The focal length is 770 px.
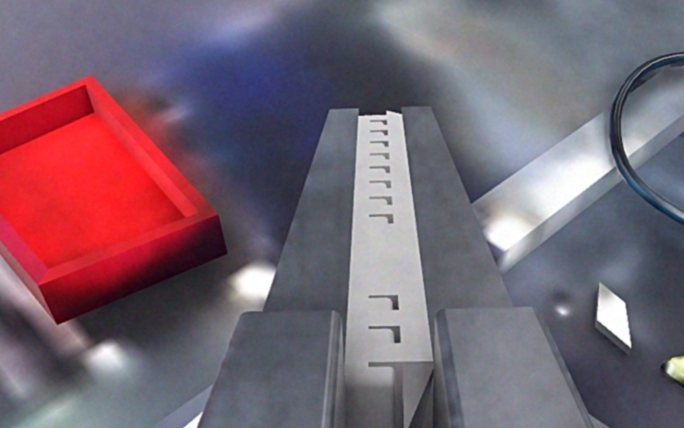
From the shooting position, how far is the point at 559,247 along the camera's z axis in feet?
1.478

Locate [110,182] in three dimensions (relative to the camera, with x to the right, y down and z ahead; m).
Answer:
(-0.149, -0.020, 0.494)

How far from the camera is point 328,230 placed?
6.2cm

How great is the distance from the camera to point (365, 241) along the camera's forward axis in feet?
0.200

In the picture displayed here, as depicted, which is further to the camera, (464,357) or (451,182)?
(451,182)

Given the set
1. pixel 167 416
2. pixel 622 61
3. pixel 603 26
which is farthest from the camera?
pixel 603 26

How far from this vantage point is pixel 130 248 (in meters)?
0.414

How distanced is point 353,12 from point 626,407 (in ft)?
1.403

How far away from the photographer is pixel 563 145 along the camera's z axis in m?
0.510

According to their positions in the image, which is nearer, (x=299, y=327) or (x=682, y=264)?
(x=299, y=327)

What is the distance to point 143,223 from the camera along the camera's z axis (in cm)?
46.4

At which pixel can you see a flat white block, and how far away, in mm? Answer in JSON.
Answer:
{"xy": [607, 320], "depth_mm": 400}

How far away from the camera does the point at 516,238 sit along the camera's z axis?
44.5 cm

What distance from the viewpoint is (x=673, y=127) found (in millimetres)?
533

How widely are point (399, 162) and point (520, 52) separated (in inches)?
22.54

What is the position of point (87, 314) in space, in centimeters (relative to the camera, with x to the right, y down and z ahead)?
(-14.0, 5.5, 42.1)

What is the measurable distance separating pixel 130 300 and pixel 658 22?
48.9cm

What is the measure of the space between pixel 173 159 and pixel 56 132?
88mm
